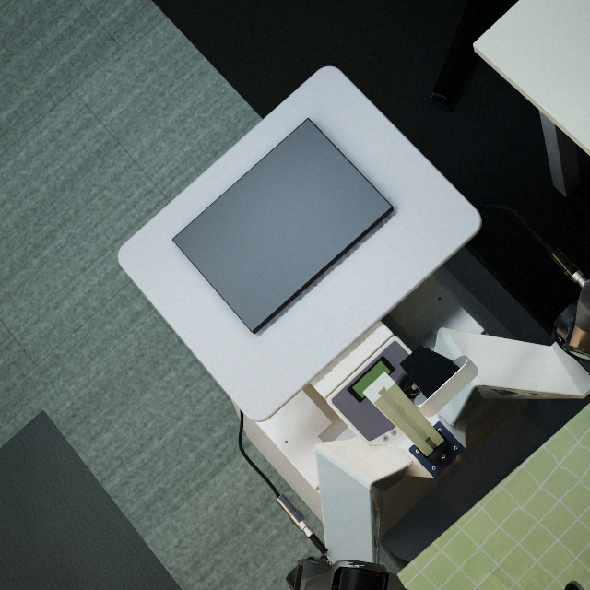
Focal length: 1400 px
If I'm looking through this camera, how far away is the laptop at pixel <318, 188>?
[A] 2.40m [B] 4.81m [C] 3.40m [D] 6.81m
[A] 2.40m
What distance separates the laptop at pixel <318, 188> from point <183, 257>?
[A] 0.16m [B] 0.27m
[B] 0.27m
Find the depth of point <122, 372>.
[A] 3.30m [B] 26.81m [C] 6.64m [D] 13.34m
[A] 3.30m
